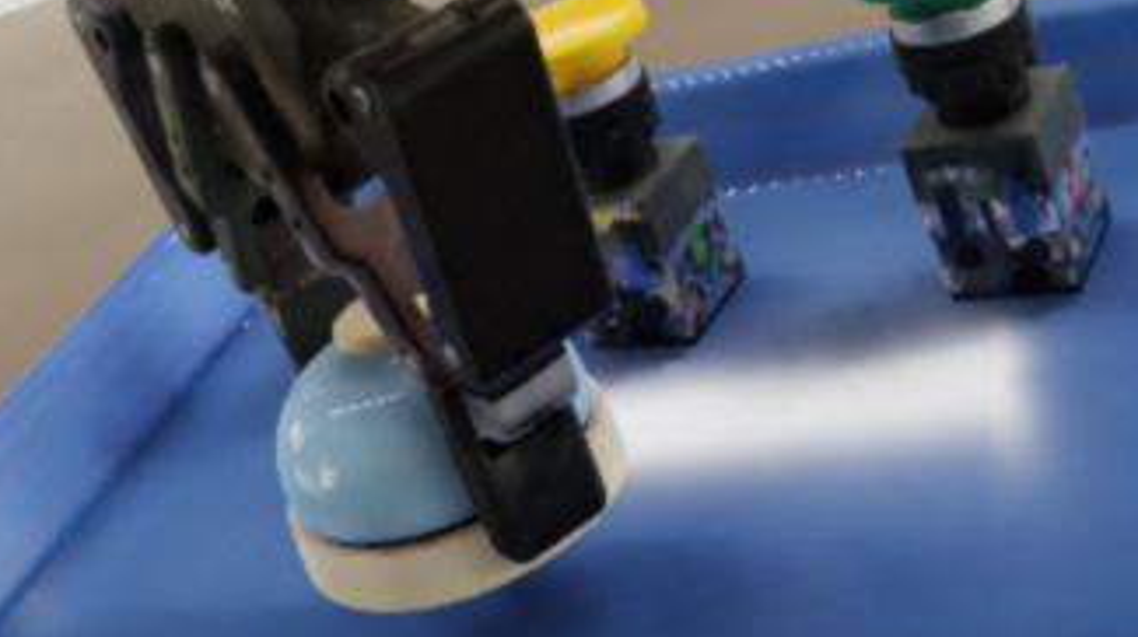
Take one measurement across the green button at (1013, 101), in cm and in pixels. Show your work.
True span: about 3.6 cm
Edges: (907, 133), (1074, 83)
Apparent span = sqrt((1074 - 907)^2 + (133 - 83)^2) = 174 px
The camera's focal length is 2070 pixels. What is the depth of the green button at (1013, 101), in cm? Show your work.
Distance from the camera = focal length * true span / apparent span = 2070 * 3.6 / 174 = 42.8 cm
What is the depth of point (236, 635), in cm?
43.3
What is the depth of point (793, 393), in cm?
43.8
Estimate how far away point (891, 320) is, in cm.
45.1
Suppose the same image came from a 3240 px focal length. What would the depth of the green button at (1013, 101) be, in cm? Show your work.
Distance from the camera = focal length * true span / apparent span = 3240 * 3.6 / 174 = 67.0 cm
